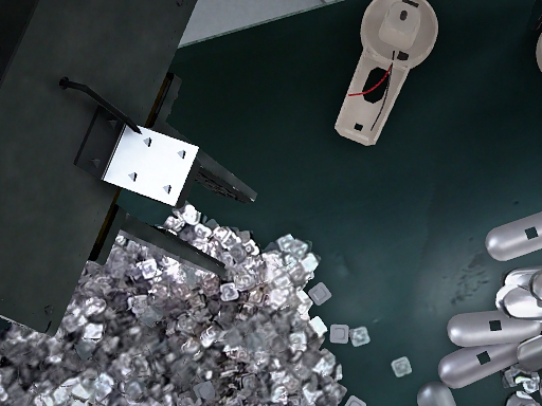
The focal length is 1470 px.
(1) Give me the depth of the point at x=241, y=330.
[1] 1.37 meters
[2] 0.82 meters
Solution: 2
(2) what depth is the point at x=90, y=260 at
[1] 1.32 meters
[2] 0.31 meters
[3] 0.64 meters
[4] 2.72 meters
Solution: 3
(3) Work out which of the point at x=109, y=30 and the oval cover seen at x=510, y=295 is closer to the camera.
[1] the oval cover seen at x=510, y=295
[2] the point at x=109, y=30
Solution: 2
